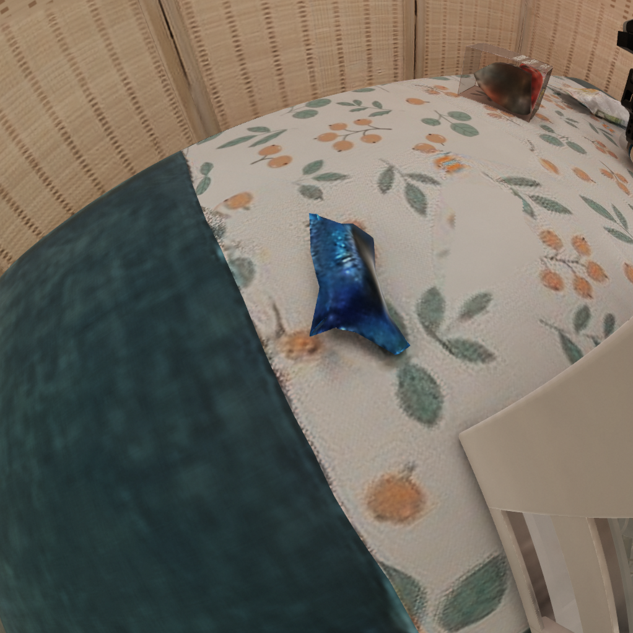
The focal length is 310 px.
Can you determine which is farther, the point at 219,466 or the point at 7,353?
the point at 7,353

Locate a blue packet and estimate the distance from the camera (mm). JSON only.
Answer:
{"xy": [350, 248], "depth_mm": 160}

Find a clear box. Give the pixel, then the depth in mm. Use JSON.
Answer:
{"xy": [494, 88], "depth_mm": 287}

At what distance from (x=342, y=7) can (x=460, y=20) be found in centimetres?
34.1

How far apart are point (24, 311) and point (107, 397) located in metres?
0.196

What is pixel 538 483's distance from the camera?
0.241 ft

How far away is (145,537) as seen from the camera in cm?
12.7

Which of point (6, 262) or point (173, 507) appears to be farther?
point (6, 262)

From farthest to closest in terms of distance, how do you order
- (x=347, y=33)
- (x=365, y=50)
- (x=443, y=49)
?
1. (x=443, y=49)
2. (x=365, y=50)
3. (x=347, y=33)

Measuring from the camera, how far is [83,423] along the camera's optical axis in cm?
16.5

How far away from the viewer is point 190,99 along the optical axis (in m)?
0.462

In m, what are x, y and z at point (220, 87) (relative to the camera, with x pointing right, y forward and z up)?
(-0.186, 0.469, 0.443)

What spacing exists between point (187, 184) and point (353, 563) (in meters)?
0.338

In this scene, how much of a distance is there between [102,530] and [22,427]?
0.128 m

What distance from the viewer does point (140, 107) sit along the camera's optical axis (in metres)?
0.396

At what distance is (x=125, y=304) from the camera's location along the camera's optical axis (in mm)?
211

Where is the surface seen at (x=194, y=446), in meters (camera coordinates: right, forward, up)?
(-0.068, 0.153, -0.072)

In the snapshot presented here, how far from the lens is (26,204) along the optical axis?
0.315m

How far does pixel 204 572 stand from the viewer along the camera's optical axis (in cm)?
11.6
